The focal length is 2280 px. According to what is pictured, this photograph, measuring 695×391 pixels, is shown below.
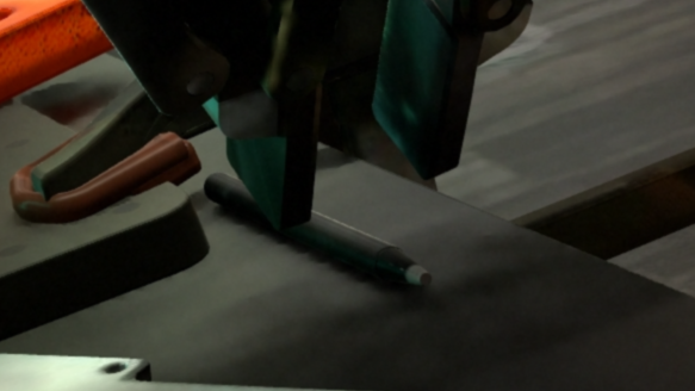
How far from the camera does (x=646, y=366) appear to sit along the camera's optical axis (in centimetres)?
36.6

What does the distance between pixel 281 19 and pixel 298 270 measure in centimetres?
8.4

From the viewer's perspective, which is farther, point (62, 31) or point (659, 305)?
point (62, 31)

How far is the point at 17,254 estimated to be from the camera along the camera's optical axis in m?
0.458

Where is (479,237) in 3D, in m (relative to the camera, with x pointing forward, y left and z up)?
(0.441, -0.026, -0.008)

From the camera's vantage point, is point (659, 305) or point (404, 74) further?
point (404, 74)

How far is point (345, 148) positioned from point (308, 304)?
0.298ft

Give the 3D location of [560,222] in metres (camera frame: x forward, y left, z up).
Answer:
(1.223, -0.114, -0.014)

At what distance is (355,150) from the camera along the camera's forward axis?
0.513 meters

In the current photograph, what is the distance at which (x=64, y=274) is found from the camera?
0.453 meters

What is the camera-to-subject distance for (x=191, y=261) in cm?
46.4

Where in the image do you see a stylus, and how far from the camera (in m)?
(361,252), 0.430 m

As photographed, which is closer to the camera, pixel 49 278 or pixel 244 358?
pixel 244 358

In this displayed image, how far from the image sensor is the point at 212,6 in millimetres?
384

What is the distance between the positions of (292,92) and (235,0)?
18mm

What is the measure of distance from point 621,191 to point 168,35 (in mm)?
893

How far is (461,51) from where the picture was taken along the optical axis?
411 millimetres

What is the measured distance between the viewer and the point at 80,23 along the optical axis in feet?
1.947
